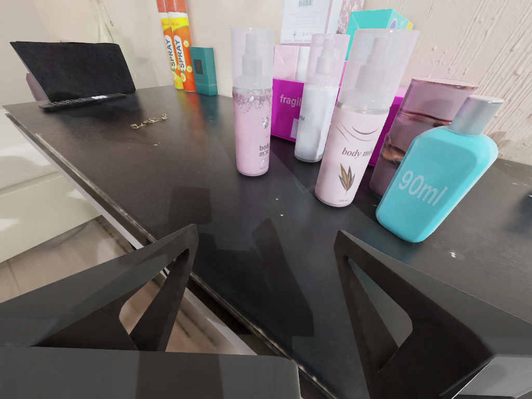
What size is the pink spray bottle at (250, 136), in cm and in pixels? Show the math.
Actual size ≈ 11.6 cm
Edge pixels: (250, 176), (252, 89)
Size in the image = √((252 − 250)² + (176 − 89)²) = 87 px
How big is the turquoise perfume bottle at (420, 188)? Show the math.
Actual size ≈ 11.1 cm
Edge pixels: (386, 228), (467, 135)
Size in the image = √((467 − 386)² + (228 − 135)²) = 123 px
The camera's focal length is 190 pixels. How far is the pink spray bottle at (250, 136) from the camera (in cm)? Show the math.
Distance from the camera = focal length × actual size / size in the image = 190 × 11.6 / 87 = 25.3 cm
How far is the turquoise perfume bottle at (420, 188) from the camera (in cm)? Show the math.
Distance from the camera = focal length × actual size / size in the image = 190 × 11.1 / 123 = 17.1 cm
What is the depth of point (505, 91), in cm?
35.3
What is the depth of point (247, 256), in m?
0.19
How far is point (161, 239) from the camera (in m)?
0.09
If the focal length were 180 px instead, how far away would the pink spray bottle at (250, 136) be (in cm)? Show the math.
Distance from the camera = focal length × actual size / size in the image = 180 × 11.6 / 87 = 24.0 cm
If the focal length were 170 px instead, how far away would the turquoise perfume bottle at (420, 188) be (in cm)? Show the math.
Distance from the camera = focal length × actual size / size in the image = 170 × 11.1 / 123 = 15.3 cm
